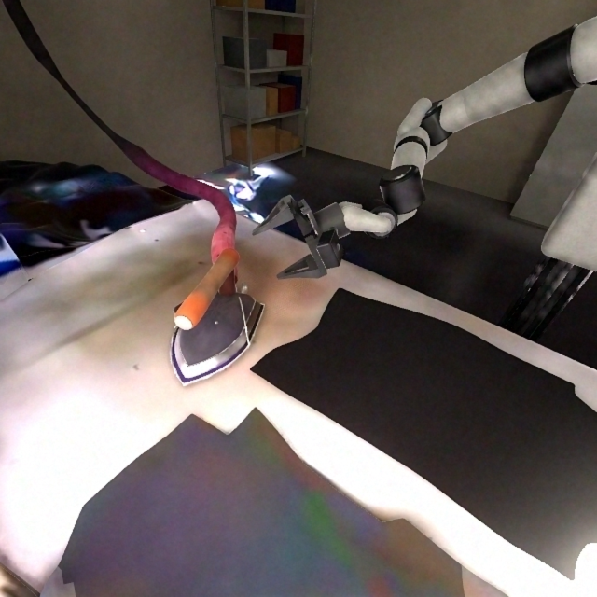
Point <367, 539> vs the pink iron hose @ <22, 20>: is the first one nearer the camera? Return a boolean.
True
Please tell me the depth of point <472, 420> as seen from the camera. I need it in m.
0.516
What distance is the dark grey iron @ <210, 331> from the camera at in m?
0.561
